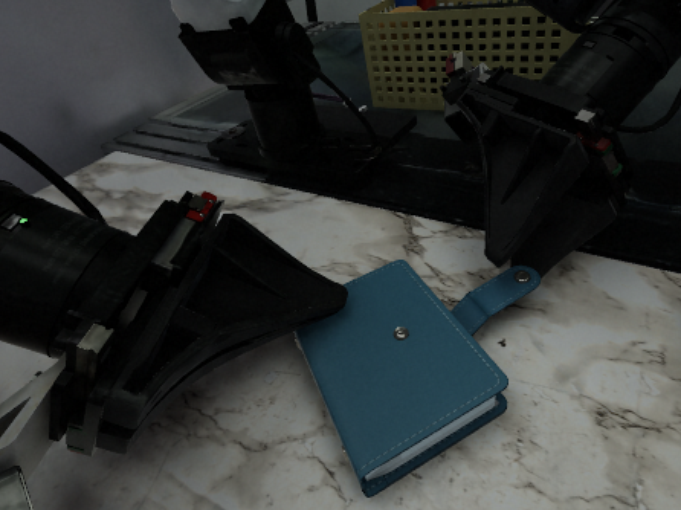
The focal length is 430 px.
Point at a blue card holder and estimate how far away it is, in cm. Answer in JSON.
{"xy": [408, 364], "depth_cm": 21.4}
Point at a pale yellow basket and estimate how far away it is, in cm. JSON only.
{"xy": [419, 103], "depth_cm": 51.0}
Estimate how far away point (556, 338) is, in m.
0.241
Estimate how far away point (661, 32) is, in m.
0.256
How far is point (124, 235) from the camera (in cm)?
19.0
